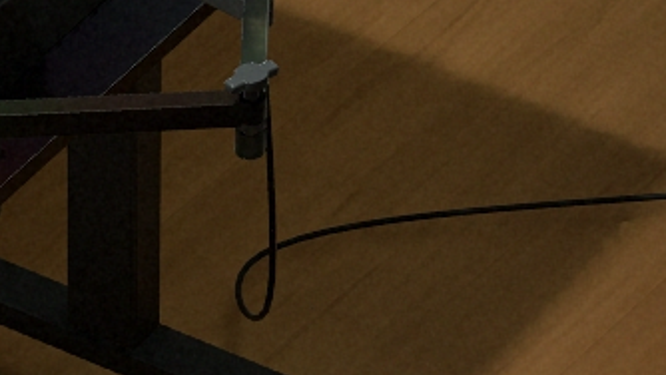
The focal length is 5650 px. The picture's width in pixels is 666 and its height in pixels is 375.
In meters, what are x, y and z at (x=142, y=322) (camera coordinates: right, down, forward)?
(-0.182, 0.128, 5.384)

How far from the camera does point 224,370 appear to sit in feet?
17.633

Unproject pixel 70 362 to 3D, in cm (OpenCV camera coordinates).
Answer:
(-25.8, 17.1, 555.1)

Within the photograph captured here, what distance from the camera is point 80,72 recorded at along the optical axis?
4599 millimetres

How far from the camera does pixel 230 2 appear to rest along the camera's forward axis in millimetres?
4159

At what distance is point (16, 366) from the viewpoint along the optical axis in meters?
5.543

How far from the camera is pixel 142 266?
5342 millimetres

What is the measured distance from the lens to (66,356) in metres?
5.558

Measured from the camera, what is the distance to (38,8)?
4.576 metres

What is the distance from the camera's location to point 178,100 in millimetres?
3962

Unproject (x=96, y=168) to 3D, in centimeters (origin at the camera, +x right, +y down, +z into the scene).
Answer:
(-22.1, -1.8, 528.4)

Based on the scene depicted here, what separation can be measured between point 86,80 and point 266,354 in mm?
1019

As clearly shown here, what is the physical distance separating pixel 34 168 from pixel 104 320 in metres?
0.885

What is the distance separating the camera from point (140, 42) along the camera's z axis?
4.634 metres
